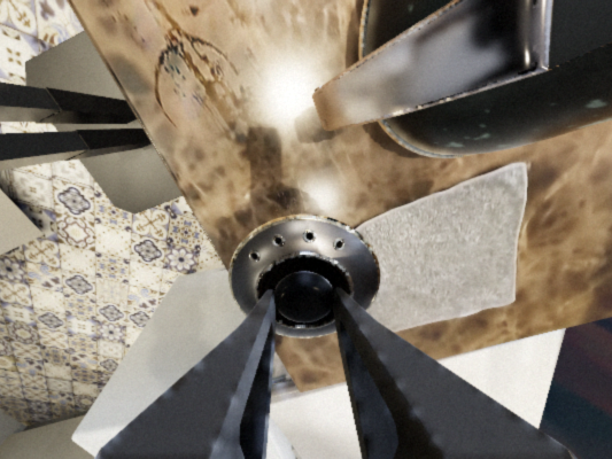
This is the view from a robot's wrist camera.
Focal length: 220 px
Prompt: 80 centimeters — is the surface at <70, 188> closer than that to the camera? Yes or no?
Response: No.

